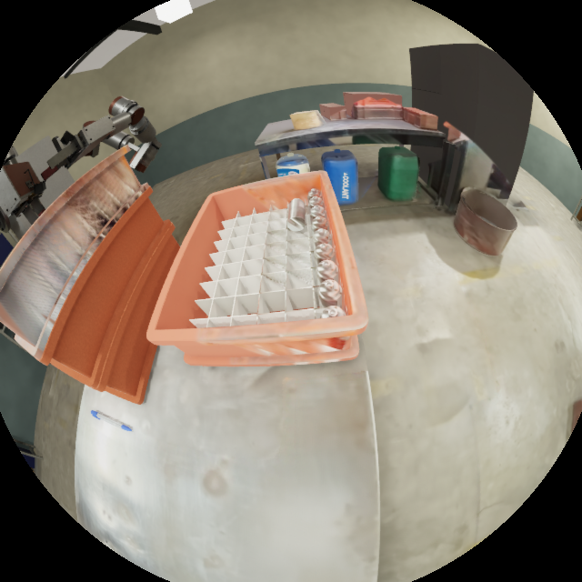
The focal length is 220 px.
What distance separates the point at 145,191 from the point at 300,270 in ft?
1.321

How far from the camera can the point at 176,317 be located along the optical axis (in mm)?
354

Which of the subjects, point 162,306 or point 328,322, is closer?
point 328,322

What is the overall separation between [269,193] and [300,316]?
0.362 meters

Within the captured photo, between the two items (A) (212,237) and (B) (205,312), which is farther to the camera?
(A) (212,237)

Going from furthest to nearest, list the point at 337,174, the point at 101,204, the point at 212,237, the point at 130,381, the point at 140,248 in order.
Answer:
the point at 337,174, the point at 212,237, the point at 140,248, the point at 130,381, the point at 101,204

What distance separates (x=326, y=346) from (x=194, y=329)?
197 millimetres

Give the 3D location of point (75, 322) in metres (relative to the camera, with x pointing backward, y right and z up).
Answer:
(-0.231, -0.360, -0.052)

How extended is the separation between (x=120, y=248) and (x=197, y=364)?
28.5 centimetres

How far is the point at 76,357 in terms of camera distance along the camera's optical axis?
0.731 ft

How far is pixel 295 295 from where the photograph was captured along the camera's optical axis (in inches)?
15.06

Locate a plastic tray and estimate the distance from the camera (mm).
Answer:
(91, 214), 262 mm

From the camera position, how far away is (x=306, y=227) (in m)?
0.473

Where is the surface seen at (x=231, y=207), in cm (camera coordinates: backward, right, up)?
(-57.1, -16.9, 23.7)

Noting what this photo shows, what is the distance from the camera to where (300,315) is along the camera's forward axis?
1.158 ft

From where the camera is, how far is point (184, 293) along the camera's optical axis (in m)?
0.386

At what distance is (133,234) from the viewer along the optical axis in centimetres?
37.7

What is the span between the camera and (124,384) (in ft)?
1.037
